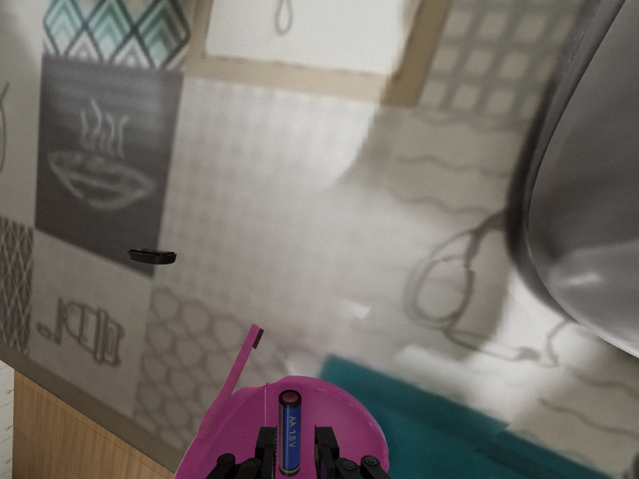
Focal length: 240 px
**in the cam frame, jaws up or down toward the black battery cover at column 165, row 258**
Up.

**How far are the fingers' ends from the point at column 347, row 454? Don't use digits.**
Four centimetres.

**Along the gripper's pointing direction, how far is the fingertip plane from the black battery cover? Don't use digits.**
Two centimetres.

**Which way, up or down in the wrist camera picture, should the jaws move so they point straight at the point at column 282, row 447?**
Down.

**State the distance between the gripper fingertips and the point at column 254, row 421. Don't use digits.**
Three centimetres.

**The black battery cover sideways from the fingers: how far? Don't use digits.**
Left eight centimetres.

